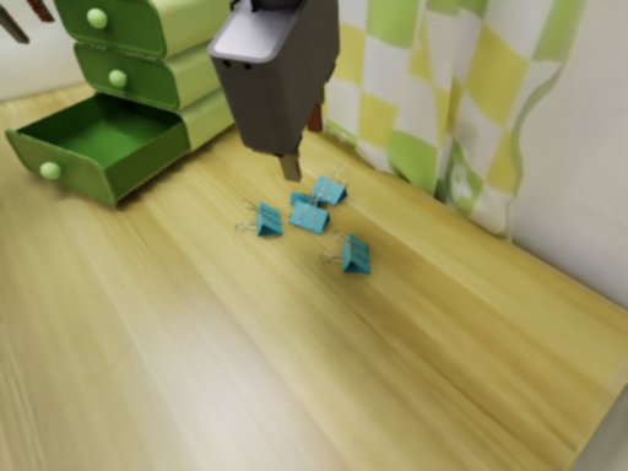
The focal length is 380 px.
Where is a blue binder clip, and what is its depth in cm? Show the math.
Location: (335, 189)
Endpoints: (320, 175), (345, 190)
Apparent size = √((345 - 320)² + (190 - 175)²) = 29 px
Physical size ≈ 4.2 cm
Depth = focal length × physical size / apparent size = 380 × 4.2 / 29 = 55.0 cm
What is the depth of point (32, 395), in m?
0.326
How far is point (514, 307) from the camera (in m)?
0.396
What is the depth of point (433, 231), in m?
0.481
